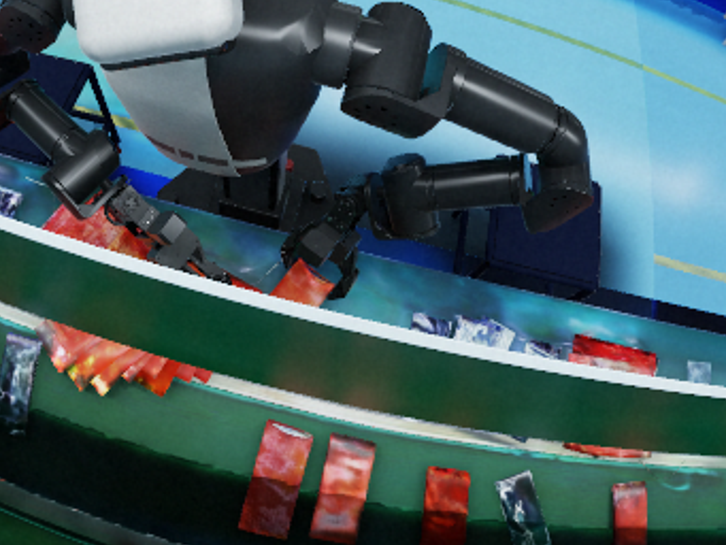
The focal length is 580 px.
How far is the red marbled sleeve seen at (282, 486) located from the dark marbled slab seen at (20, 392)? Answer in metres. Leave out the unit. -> 0.528
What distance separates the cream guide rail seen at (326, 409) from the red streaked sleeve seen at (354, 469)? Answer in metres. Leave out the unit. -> 0.123
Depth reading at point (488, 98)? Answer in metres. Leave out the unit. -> 0.653
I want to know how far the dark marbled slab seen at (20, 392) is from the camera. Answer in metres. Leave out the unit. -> 0.968
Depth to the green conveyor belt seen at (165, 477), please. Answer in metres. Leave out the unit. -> 0.984
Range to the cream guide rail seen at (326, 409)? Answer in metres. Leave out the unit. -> 1.064
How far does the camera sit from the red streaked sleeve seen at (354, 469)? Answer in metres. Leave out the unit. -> 1.030
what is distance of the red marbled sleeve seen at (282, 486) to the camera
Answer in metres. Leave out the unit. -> 0.997
